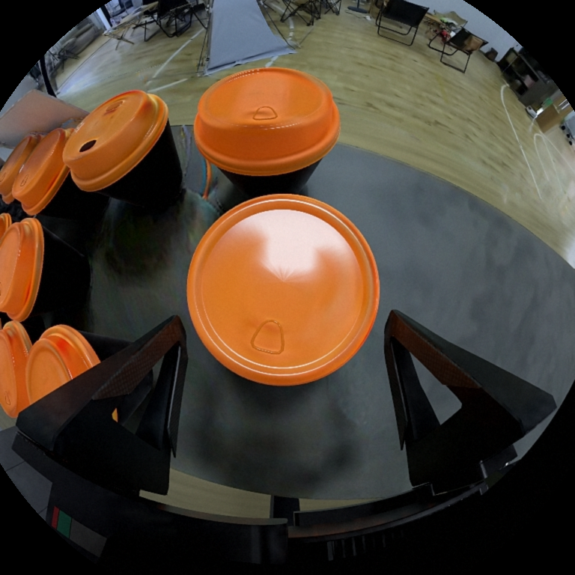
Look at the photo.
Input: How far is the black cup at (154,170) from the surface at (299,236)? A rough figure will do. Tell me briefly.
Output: They're about 13 centimeters apart.
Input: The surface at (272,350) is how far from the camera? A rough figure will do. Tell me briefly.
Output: It's about 8 centimeters away.
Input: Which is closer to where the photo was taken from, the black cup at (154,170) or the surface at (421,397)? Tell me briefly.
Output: The surface at (421,397) is closer.
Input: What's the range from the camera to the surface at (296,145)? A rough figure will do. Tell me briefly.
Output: 10 centimeters, roughly.
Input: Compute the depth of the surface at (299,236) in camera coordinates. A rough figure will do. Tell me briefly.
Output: Depth: 9 centimeters.
